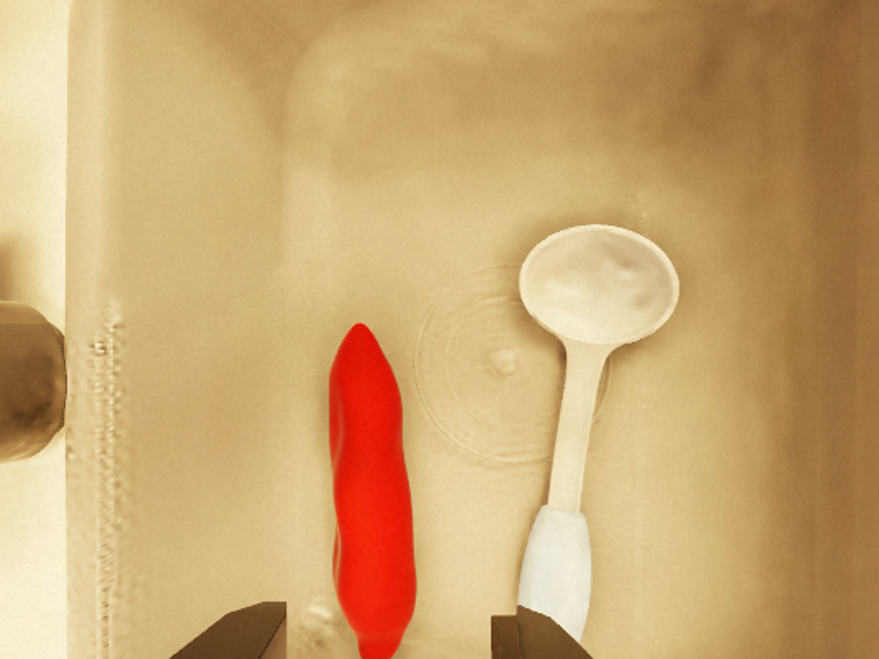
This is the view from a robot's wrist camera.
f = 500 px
Q1. Does the red chili at 357,476 lie closer than 10 centimeters to the tips of the claw?
A1. Yes.

Q2. What left-right shift would put the TCP in line with the ladle at 588,264 in cm? Reply in plain English.
A2. The lateral move that lines the hand up with the ladle at 588,264 is 5.1 centimeters to the right.

Q3. Left or right: which way must the jaws travel to line up with the point at 590,363? Reply in plain English.
A3. The side of the gripper that the point at 590,363 is on is the right.

Q4. What is the Euclidean distance from the gripper fingertips to the point at 419,76 in cm? Reply in plain English.
A4. The gap from the gripper tips to the point at 419,76 is around 15.8 centimeters.

Q5. Along the direction of approach, how far does the ladle at 588,264 lie ahead of the tips in cm? Reply in plain English.
A5. The gripper's remaining advance to be level with the ladle at 588,264 is 4.1 centimeters.

